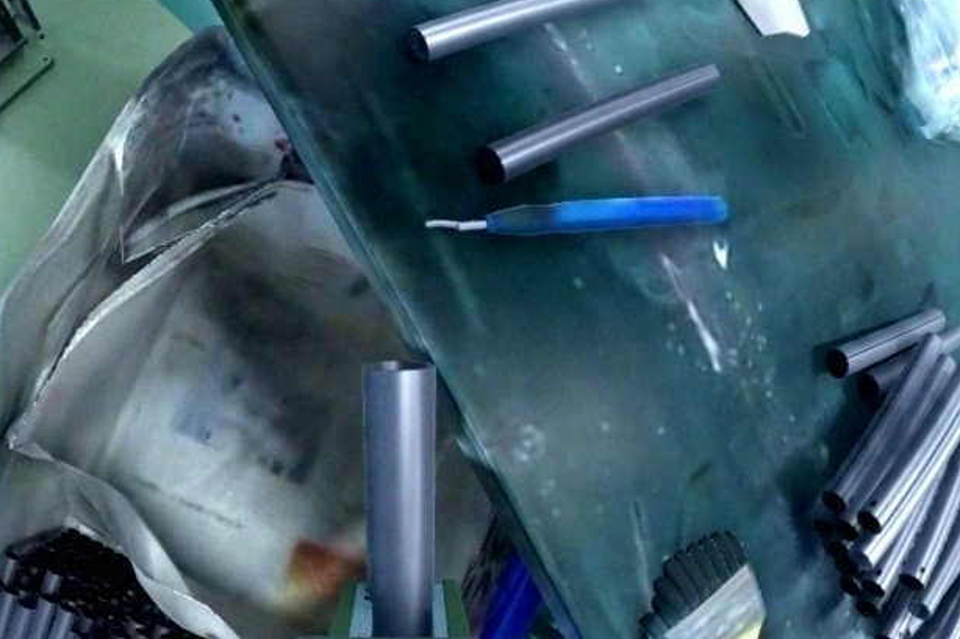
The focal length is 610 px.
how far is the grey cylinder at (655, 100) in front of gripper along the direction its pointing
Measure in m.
0.118 metres
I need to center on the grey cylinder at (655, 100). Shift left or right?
Right
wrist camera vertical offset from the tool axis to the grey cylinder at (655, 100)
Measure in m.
Up by 0.169 metres
